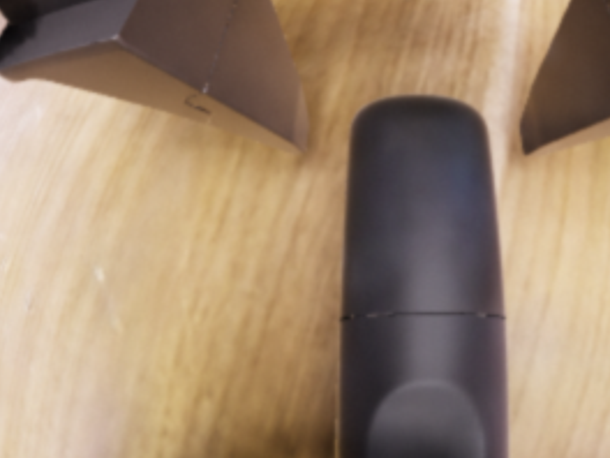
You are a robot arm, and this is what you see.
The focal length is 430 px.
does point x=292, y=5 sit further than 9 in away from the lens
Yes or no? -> no
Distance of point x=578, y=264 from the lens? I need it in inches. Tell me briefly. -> The photo places point x=578, y=264 at a depth of 4.1 in.
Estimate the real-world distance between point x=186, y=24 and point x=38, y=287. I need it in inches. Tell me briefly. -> Point x=186, y=24 and point x=38, y=287 are 4.9 in apart.
